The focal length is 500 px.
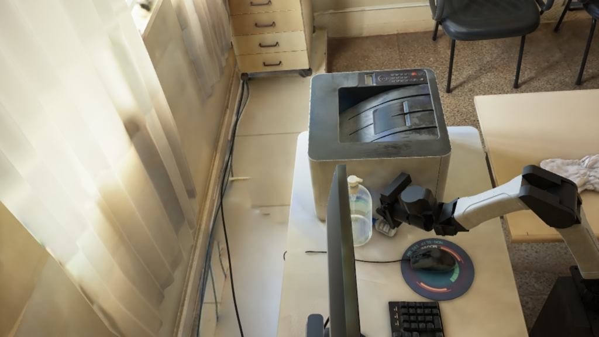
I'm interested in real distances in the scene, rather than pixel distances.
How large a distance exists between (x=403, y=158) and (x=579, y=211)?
418 millimetres

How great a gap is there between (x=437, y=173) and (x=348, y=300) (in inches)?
24.84

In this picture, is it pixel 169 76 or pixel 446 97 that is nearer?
pixel 169 76

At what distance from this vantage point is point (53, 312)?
121.2cm

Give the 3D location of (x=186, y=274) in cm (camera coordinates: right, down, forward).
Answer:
(-47.2, 44.1, 210.2)

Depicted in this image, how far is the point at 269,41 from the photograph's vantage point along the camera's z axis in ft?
9.433

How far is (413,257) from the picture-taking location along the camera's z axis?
1.373m

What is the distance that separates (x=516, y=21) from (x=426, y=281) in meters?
1.804

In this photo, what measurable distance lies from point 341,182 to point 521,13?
210.1 centimetres

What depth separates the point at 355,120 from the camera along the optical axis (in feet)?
4.994

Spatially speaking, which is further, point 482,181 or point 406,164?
point 482,181

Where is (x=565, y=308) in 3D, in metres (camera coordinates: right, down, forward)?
(0.675, 0.356, 1.278)

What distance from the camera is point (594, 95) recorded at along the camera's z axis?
1.725 metres

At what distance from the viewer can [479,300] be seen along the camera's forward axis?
1294mm

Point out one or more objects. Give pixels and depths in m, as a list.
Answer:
- black monitor (338, 278): 0.867 m
- black mouse (433, 259): 1.342 m
- chest drawer (251, 62): 2.991 m
- chair (499, 12): 2.637 m

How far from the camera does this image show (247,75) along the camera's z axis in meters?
3.105

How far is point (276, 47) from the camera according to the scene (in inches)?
114.12

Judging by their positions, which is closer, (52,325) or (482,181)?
(52,325)
